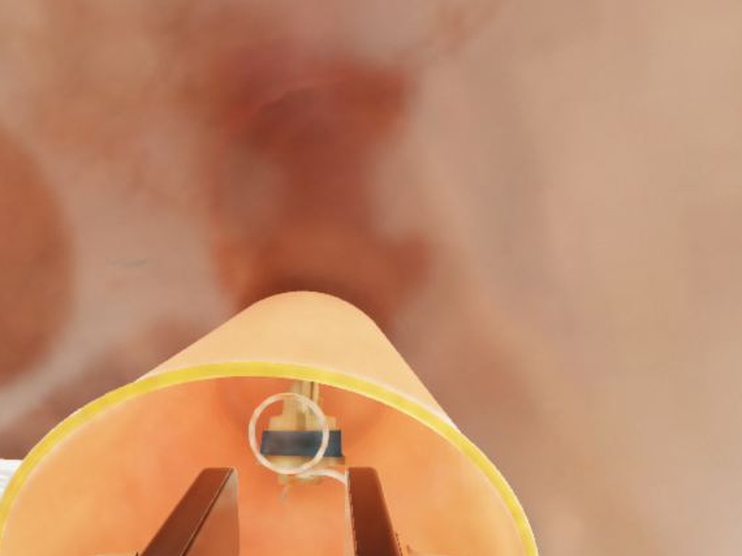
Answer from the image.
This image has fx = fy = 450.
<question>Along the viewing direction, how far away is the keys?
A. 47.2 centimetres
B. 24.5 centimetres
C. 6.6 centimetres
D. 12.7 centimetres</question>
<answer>D.</answer>
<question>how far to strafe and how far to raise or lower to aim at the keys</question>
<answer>Right 0.3 centimetres, up 0.0 centimetres.</answer>
